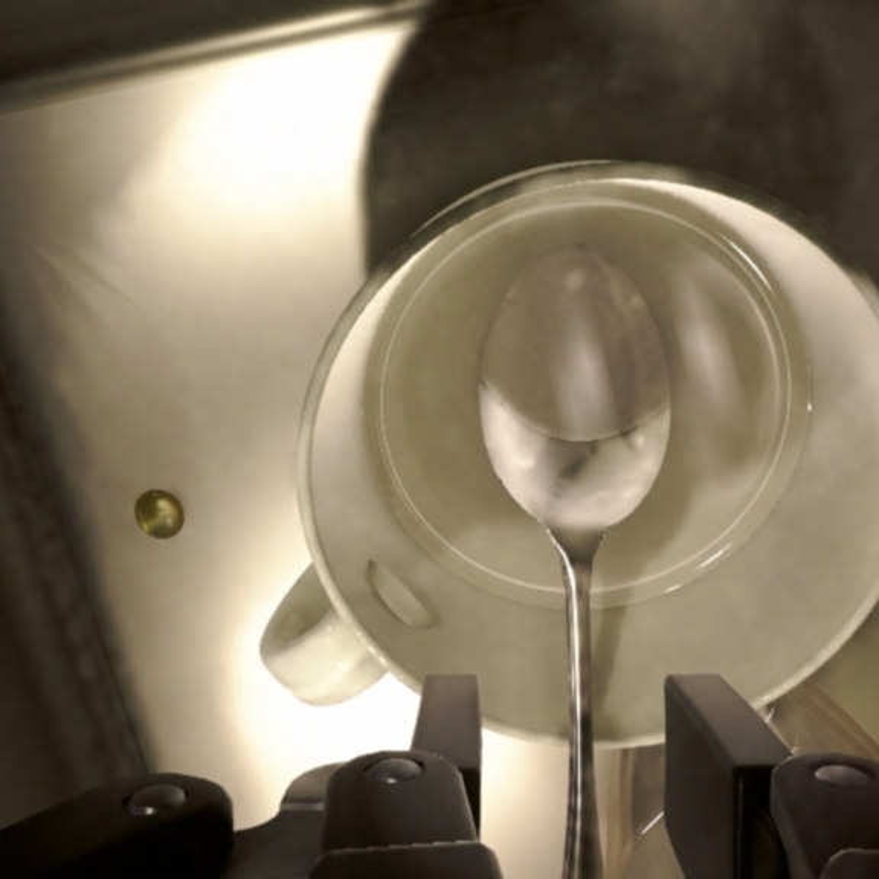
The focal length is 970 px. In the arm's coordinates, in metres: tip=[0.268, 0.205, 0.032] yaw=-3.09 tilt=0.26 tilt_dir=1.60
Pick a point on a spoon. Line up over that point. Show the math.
Spoon: at (569, 492)
Spot straight below the gripper: (541, 496)
Gap right in the image ≈ 0.005 m
Gap up in the image ≈ 0.005 m
Image right, in the arm's axes = (cos(yaw), sin(yaw)) = (cos(-3.09), sin(-3.09)) = (-0.999, -0.052)
Image up, in the arm's axes = (-sin(yaw), cos(yaw)) = (0.052, -0.999)
Move = gap right × image right + gap up × image up = 0.005 × (-0.999, -0.052) + 0.005 × (0.052, -0.999) = (-0.005, -0.005) m
Target = tip + move = (0.268, 0.205) + (-0.005, -0.005) = (0.263, 0.200) m
Length of the move = √((-0.005)² + (-0.005)²) = 0.007 m
Lined up to begin with (within 0.02 m)? 0.007 < 0.02, so yes
